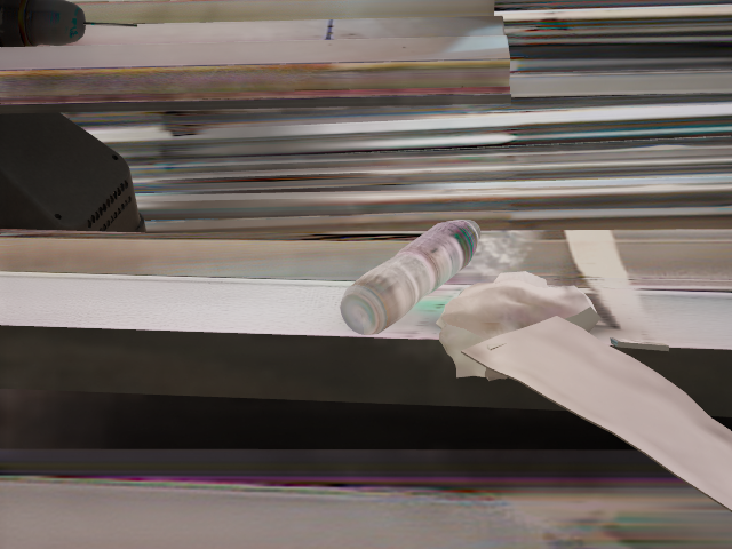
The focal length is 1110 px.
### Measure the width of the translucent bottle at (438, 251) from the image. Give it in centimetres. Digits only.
3.6

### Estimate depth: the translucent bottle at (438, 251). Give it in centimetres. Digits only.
80.6

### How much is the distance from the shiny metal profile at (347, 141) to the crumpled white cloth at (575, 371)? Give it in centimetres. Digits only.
158.1

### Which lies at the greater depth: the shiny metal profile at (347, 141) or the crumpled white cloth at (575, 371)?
shiny metal profile

